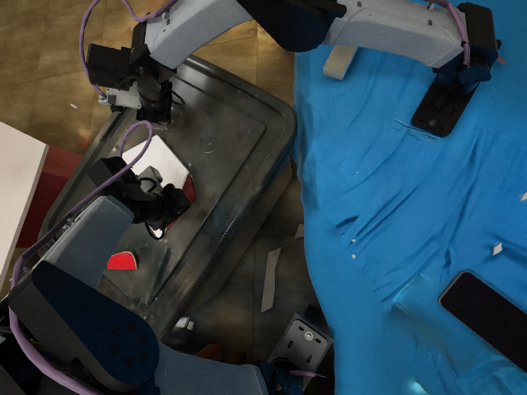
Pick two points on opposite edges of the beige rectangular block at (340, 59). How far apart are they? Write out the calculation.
Physical size ~ 4.5 cm
Opposite edges: (330, 54), (349, 64)
Apparent size = sqrt((349 - 330)**2 + (64 - 54)**2) = 21 px
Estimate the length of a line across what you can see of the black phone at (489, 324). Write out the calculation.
Physical size ~ 7.3 cm
Opposite edges: (480, 337), (508, 301)
Apparent size = sqrt((508 - 480)**2 + (337 - 301)**2) = 46 px
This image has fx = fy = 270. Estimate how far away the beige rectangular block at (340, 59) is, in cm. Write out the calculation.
Depth = focal length * physical size / apparent size = 270 * 4.5 / 21 = 57.9 cm
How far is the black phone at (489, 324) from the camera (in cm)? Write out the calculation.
Depth = focal length * physical size / apparent size = 270 * 7.3 / 46 = 42.8 cm
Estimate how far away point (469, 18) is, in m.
0.369
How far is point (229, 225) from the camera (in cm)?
62.9
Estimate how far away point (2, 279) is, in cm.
72.0
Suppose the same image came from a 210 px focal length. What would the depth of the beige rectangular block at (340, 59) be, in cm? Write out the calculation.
Depth = focal length * physical size / apparent size = 210 * 4.5 / 21 = 45.0 cm
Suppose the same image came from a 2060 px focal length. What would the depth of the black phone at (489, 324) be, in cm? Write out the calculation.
Depth = focal length * physical size / apparent size = 2060 * 7.3 / 46 = 326.9 cm
